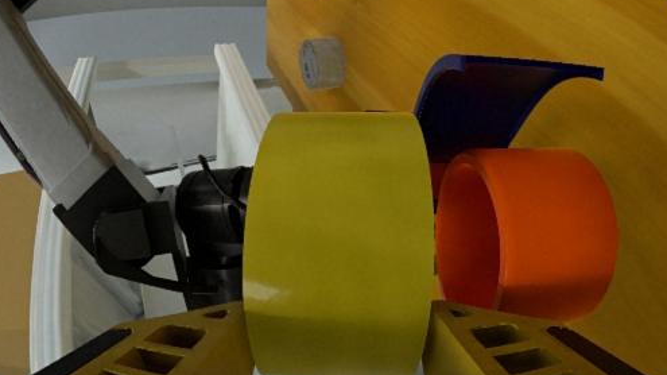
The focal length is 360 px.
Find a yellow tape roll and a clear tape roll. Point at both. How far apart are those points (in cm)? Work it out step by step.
Yellow tape roll: at (337, 248), depth ≈ 8.0 cm
Clear tape roll: at (329, 53), depth ≈ 52.6 cm
Offset across the image ≈ 17.3 cm
Depth offset = 52.6 − 8.0 = 44.6 cm
Distance = √(offset across the image² + depth offset²) = √(17.3² + 44.6²) = 47.8 cm
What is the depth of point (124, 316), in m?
0.668
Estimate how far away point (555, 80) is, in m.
0.126
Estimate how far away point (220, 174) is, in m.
0.245
